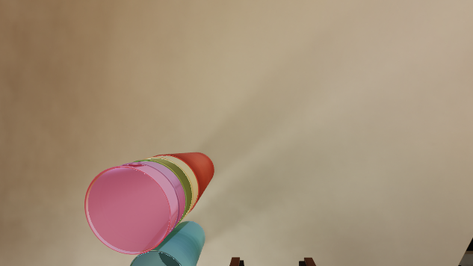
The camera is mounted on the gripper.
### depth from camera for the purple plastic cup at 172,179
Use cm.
14.8 cm

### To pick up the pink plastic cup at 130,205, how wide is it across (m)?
0.078 m

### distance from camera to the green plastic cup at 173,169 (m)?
0.157 m

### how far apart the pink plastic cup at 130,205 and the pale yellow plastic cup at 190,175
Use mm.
70 mm

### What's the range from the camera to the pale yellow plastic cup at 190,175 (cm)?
17.5 cm

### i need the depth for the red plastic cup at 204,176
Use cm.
20.7 cm

